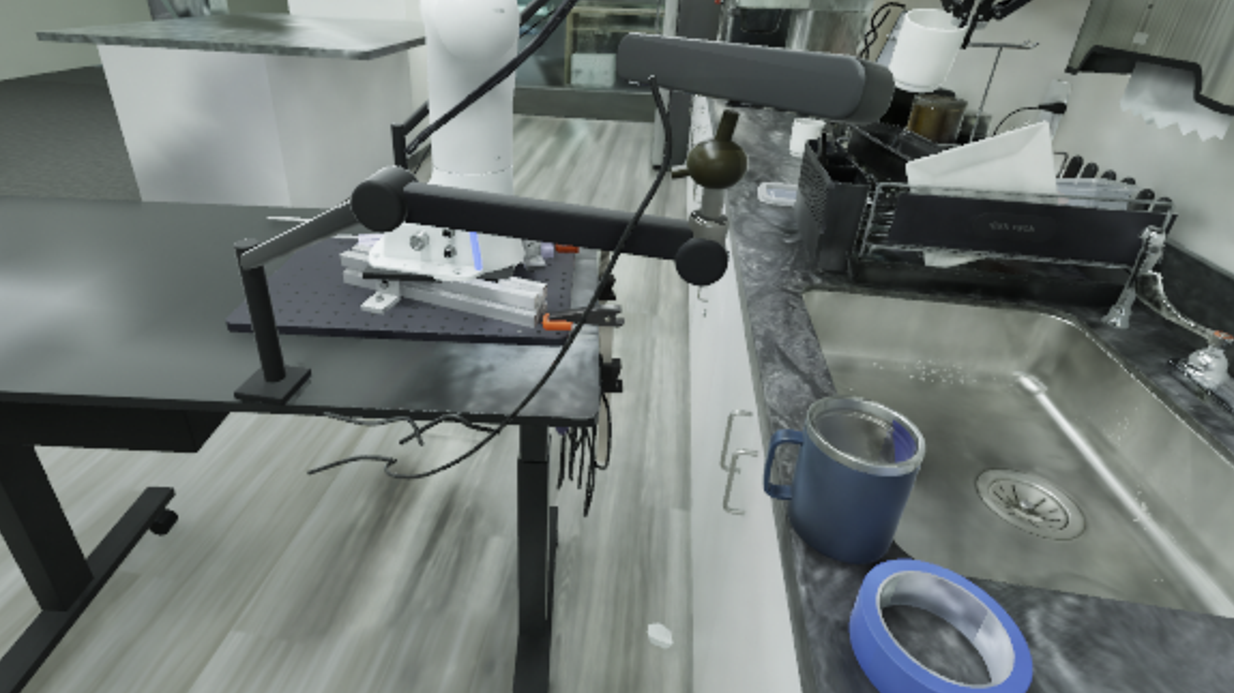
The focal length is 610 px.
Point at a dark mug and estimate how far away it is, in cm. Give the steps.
Position in the image: (838, 434)
Edges: (809, 547), (865, 399)
Apparent size = sqrt((865 - 809)^2 + (547 - 399)^2) = 158 px
Physical size: about 13.4 cm
Depth = focal length * physical size / apparent size = 610 * 13.4 / 158 = 51.7 cm
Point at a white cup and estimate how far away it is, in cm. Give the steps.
Position in the image: (911, 71)
Edges: (897, 38), (952, 62)
Apparent size = sqrt((952 - 897)^2 + (62 - 38)^2) = 60 px
Physical size: about 7.8 cm
Depth = focal length * physical size / apparent size = 610 * 7.8 / 60 = 79.3 cm
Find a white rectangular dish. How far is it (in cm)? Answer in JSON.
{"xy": [1022, 157], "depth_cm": 87.1}
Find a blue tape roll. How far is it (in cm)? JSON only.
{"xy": [1005, 666], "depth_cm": 41.1}
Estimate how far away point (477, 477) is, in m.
1.755
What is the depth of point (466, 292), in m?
0.836
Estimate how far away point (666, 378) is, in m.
2.210
